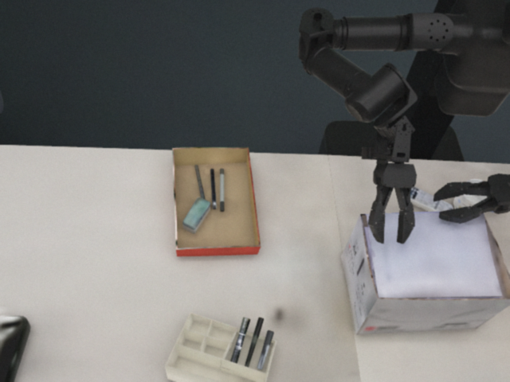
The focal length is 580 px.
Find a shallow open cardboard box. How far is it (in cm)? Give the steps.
Pixel: (214, 235)
Opposite edges: (174, 202), (254, 199)
Apparent span = √((254 - 174)² + (202 - 199)²) = 80 px
Real span ≈ 23.2 cm
Distance from the camera = focal length × real span / apparent span = 580 × 23.2 / 80 = 168.2 cm
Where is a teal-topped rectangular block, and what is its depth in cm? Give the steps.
Pixel: (194, 219)
Opposite edges: (187, 230), (205, 199)
Apparent span = √((205 - 187)² + (230 - 199)²) = 36 px
Real span ≈ 10.3 cm
Distance from the camera = focal length × real span / apparent span = 580 × 10.3 / 36 = 165.9 cm
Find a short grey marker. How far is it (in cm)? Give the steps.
Pixel: (268, 339)
Opposite edges: (258, 369), (271, 331)
Apparent span = √((271 - 258)² + (369 - 331)²) = 40 px
Real span ≈ 9.3 cm
Distance from the camera = focal length × real span / apparent span = 580 × 9.3 / 40 = 134.8 cm
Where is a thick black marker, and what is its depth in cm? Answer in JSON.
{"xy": [234, 357], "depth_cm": 137.1}
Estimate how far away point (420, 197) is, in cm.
171.7
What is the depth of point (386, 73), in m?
1.248
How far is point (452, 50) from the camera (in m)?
1.496
